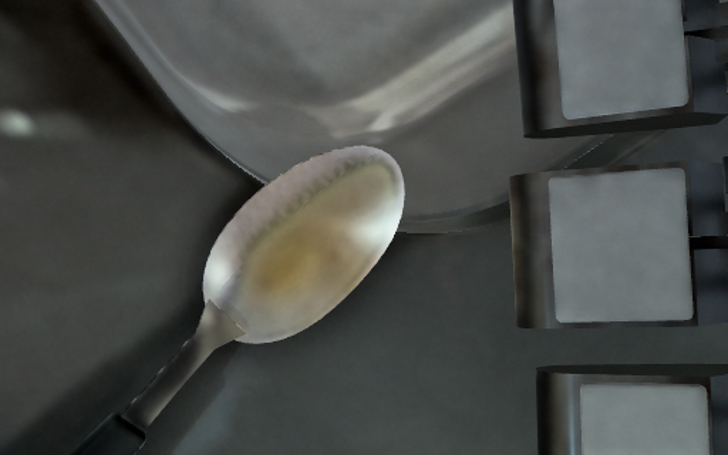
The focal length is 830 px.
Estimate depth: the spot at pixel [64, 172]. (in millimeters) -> About 198 millimeters from the camera.
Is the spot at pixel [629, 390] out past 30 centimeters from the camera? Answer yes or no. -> No.
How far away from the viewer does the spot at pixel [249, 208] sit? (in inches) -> 8.1 inches, roughly.
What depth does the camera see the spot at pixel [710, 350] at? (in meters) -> Its depth is about 0.272 meters.
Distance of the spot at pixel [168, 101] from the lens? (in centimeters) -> Depth: 20.2 centimeters.
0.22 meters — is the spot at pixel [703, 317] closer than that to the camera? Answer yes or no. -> Yes.
